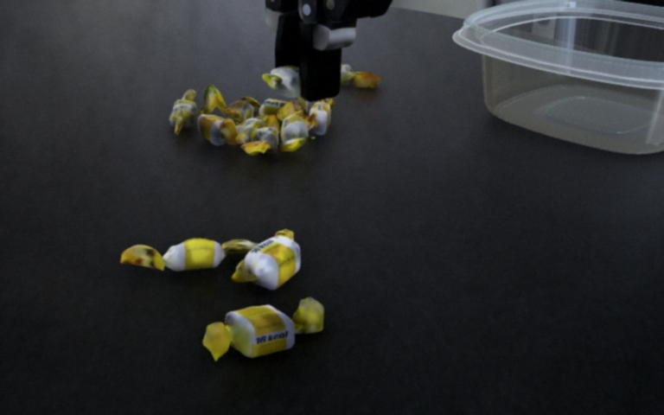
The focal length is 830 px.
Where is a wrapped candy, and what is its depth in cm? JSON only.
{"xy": [286, 87], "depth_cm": 39.4}
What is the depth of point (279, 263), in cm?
33.4
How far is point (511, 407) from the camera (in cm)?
27.3
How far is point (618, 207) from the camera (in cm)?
42.2
